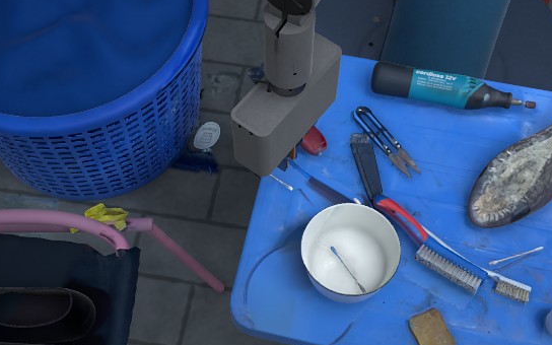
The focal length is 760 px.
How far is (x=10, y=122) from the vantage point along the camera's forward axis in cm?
121.4

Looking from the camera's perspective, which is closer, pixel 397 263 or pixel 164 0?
pixel 397 263

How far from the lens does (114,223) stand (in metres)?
1.18

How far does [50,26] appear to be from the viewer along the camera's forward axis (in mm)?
1348

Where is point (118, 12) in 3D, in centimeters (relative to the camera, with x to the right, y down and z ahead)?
(-27.9, -28.2, 134.4)

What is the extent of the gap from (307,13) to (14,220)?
0.65 metres

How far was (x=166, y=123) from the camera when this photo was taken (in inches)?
55.85

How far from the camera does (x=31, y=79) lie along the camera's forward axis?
129.2 cm

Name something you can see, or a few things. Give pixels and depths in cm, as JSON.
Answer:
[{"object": "pink folding chair", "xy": [76, 264], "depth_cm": 109.0}, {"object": "dark shoe", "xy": [51, 325], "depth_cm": 99.2}, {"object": "worn shoe", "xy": [531, 177], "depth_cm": 92.3}, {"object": "thread snips", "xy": [406, 158], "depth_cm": 98.4}, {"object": "tan sponge", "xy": [433, 340], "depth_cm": 86.4}, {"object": "white enamel pot", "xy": [350, 237], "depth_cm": 92.9}]

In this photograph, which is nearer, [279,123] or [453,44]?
[279,123]

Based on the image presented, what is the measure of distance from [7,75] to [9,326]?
1.548 feet

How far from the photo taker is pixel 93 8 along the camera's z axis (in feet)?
4.49

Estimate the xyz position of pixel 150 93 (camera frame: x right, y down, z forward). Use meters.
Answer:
(-0.205, -0.129, 1.245)

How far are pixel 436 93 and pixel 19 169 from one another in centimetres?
82.5

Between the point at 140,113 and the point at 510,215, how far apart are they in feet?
2.13

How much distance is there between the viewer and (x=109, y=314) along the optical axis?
1041 millimetres

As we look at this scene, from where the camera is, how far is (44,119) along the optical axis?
1.22m
